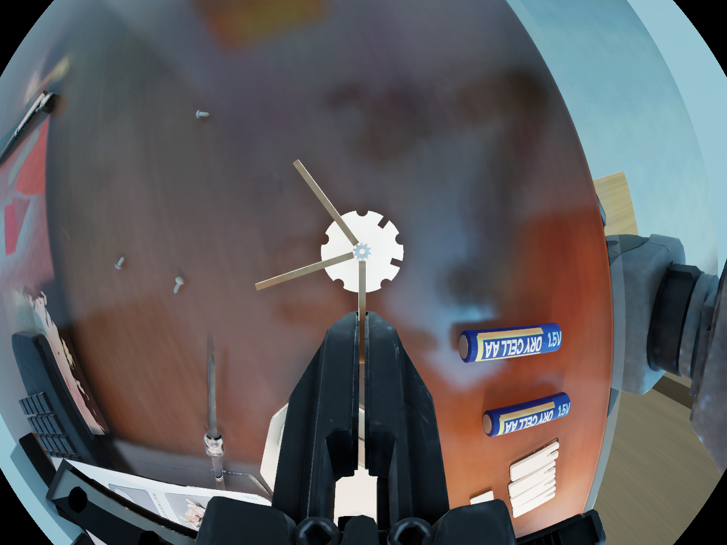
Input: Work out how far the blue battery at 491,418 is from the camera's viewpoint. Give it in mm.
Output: 111
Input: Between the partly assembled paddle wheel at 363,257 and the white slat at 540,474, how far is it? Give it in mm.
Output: 181
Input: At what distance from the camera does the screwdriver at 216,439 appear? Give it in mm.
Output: 110
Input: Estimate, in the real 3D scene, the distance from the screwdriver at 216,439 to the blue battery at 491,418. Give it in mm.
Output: 133
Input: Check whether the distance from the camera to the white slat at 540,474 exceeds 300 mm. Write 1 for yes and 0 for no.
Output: 0
